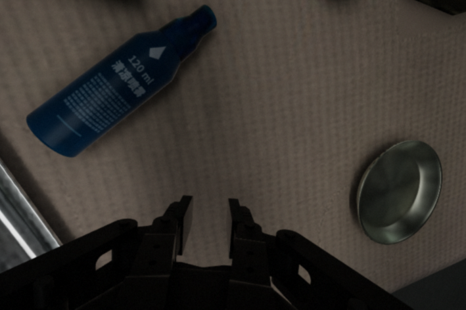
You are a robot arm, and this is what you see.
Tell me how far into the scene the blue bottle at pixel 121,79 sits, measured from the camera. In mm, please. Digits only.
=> 153
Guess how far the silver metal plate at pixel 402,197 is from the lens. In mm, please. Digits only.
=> 306
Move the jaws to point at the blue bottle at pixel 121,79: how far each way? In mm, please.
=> left by 62, up by 91
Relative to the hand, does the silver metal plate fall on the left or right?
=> right
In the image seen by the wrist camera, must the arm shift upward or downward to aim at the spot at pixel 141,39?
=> up
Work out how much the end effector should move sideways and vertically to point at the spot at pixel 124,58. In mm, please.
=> left by 59, up by 105
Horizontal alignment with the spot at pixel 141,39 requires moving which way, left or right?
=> left
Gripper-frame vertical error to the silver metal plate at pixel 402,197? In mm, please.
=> down by 44
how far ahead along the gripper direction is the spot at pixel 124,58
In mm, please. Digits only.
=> 19
